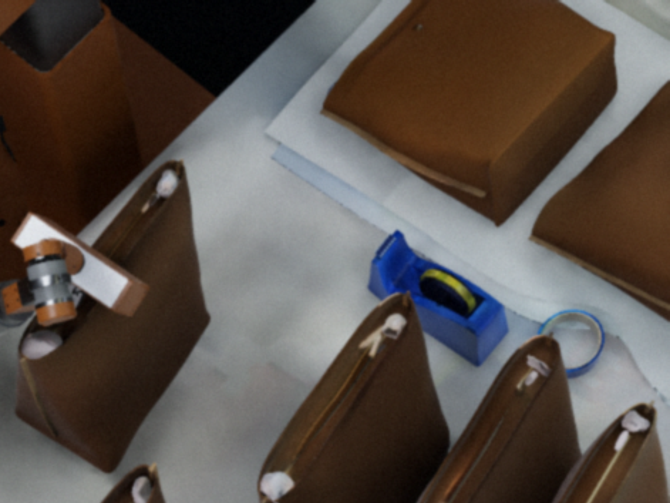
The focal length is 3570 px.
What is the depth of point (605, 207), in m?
4.723
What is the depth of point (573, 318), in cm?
475.9
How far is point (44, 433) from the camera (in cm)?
466.6
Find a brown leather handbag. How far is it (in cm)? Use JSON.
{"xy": [455, 97], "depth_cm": 477.2}
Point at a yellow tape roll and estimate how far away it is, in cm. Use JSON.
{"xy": [431, 285], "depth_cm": 472.8}
